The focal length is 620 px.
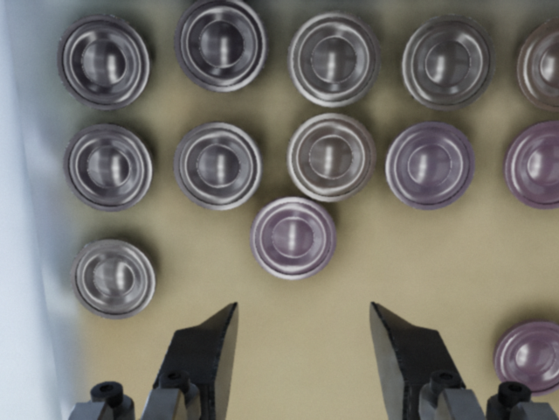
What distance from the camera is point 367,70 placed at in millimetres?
217

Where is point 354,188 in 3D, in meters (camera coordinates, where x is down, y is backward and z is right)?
(-0.008, -0.228, 0.028)

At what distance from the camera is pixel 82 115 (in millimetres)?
234

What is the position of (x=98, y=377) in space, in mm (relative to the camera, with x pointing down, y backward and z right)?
(70, -262, -76)

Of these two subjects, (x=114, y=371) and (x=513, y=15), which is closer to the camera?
(x=513, y=15)

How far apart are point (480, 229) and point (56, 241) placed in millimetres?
167

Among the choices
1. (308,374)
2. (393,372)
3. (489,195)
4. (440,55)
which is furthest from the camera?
(308,374)

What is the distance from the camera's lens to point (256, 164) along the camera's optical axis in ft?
0.74

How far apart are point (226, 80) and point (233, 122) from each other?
0.02 meters

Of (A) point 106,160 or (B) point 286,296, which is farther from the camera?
(B) point 286,296

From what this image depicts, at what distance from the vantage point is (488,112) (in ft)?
0.76

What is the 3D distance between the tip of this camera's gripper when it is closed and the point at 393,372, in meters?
0.05

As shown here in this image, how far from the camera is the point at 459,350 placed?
25.5 centimetres

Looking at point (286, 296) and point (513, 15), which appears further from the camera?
point (286, 296)

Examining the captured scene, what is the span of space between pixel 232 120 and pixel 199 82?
0.02 metres

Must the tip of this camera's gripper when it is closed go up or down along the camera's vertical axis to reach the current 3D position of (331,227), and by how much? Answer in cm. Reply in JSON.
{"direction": "up", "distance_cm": 2.5}

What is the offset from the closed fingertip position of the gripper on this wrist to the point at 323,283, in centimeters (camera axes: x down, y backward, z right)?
(-0.2, -5.6, 1.0)

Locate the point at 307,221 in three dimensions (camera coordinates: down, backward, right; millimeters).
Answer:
(4, -233, 10)

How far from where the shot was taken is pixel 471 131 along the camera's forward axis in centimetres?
23.2

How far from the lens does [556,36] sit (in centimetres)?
21.3

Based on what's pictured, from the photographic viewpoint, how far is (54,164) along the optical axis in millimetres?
240

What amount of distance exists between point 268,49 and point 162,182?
0.07 m

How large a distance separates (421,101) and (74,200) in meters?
0.14

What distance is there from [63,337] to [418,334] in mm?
163

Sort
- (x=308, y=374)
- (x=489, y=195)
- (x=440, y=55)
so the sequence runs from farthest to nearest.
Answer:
(x=308, y=374), (x=489, y=195), (x=440, y=55)

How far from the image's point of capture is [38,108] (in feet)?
0.77

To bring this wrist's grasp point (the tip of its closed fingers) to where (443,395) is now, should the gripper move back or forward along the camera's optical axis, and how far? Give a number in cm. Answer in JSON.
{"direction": "back", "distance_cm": 7.9}
